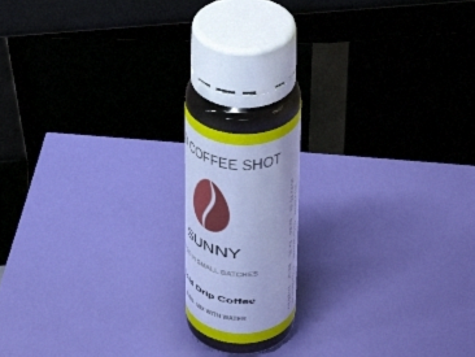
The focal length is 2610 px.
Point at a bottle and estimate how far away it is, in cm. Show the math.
Location: (247, 264)
Opposite edges: (185, 216), (298, 216)
Span in the image = 298 - 185 = 113 px
True span ≈ 2.3 cm
Depth = focal length * true span / span in the image = 2610 * 2.3 / 113 = 53.1 cm
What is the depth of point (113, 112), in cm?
107.3
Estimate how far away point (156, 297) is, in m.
0.58
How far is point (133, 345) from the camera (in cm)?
56.3
